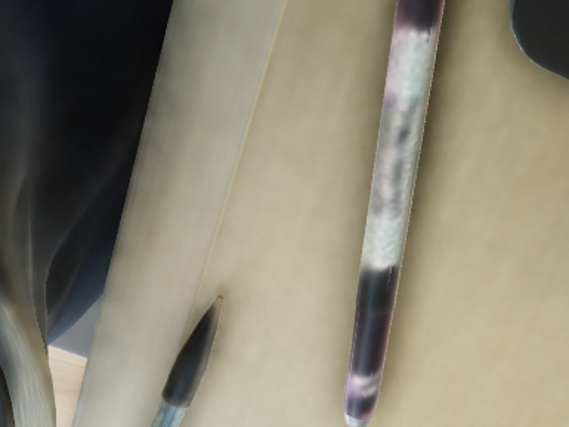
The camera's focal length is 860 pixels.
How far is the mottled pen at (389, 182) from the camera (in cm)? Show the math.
Physical size ≈ 1.0 cm
Edges: (372, 180), (415, 186)
Size in the image = √((415 - 372)² + (186 - 180)²) = 43 px
Distance from the camera = focal length · physical size / size in the image = 860 · 1.0 / 43 = 20.0 cm
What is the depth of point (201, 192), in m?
0.221
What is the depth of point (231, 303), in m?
0.234
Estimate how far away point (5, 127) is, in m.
0.196
